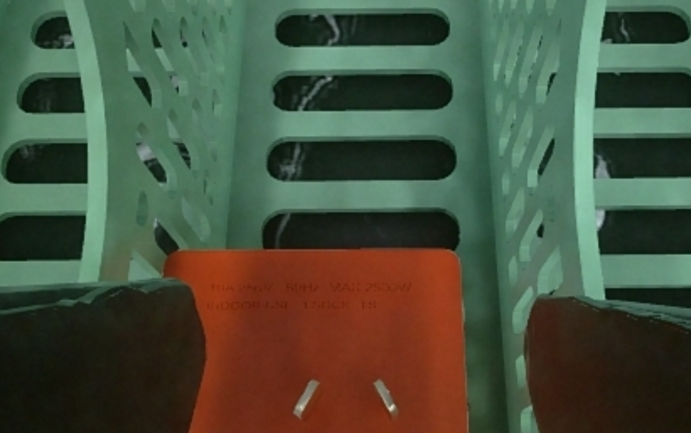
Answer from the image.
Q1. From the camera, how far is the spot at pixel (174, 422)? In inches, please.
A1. 3.1 inches

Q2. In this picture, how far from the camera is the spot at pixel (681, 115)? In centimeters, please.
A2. 21.6 centimeters

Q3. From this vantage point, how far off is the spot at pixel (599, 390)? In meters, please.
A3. 0.062 meters

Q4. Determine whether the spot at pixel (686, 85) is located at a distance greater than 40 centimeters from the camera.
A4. No

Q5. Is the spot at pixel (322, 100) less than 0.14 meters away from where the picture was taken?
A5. No

